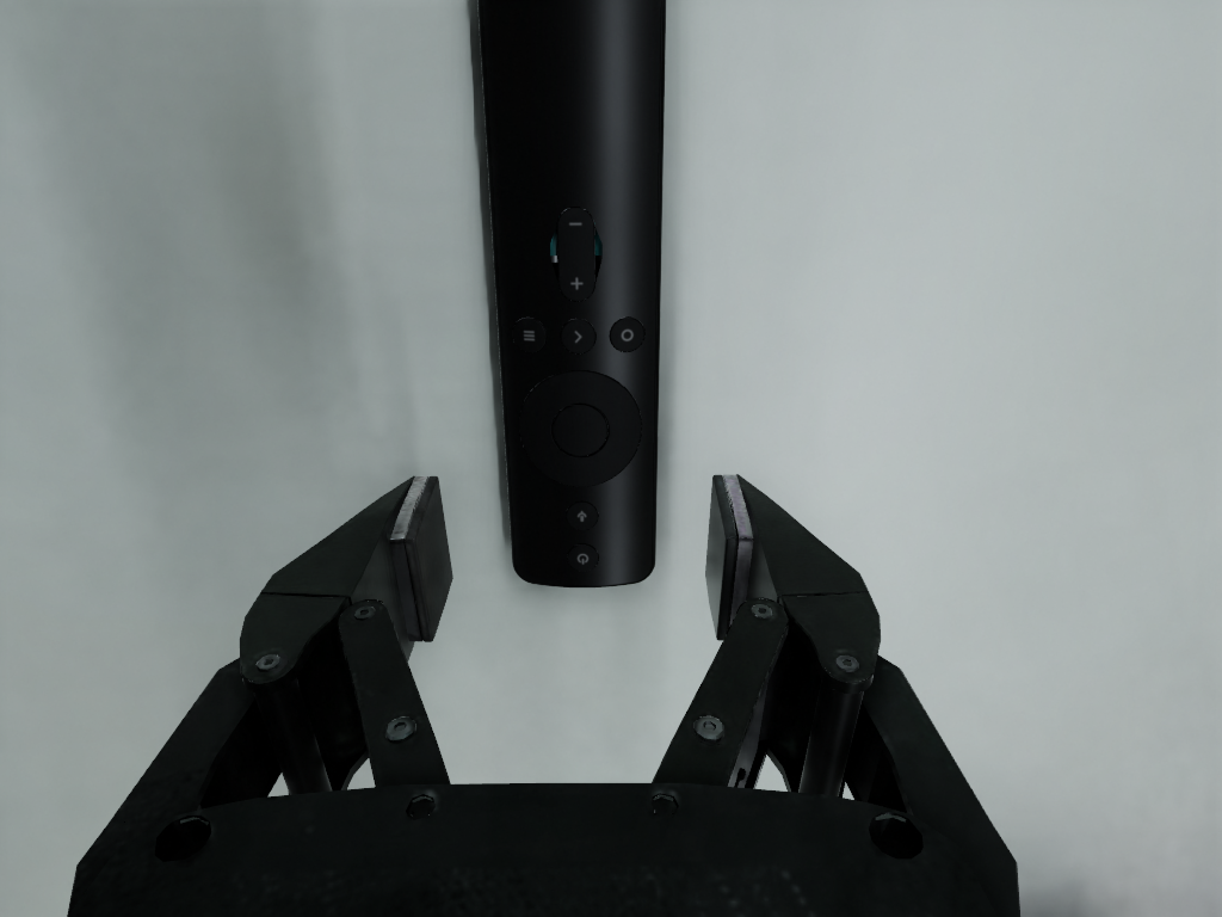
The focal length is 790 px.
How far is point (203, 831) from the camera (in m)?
0.08
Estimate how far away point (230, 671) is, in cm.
12.0
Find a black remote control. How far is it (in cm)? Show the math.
Location: (567, 223)
Edge pixels: (495, 293), (661, 293)
Size in the image = 661 − 495 = 166 px
Physical size ≈ 3.7 cm
Distance from the camera = focal length × physical size ÷ size in the image = 790 × 3.7 ÷ 166 = 17.6 cm
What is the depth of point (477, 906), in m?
0.07
